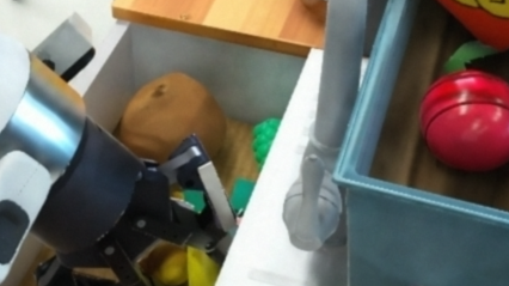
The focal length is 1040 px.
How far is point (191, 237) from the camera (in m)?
0.648
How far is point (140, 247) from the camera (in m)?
0.641
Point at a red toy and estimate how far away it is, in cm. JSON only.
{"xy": [486, 105], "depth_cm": 49.0}
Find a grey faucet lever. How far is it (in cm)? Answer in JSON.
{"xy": [307, 221], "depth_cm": 56.3}
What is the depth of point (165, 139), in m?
0.767
